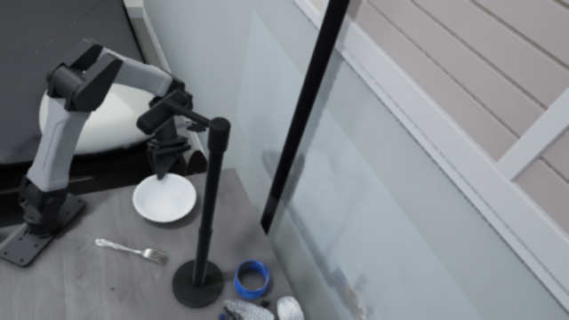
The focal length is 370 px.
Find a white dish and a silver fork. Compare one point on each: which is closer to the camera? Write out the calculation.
White dish: at (161, 207), depth: about 98.9 cm
Silver fork: at (146, 254), depth: about 88.1 cm
Comparison: 88.1 < 98.9
Closer to the camera: silver fork
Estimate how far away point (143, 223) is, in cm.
95.1
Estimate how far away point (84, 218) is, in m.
0.93
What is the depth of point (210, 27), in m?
1.57
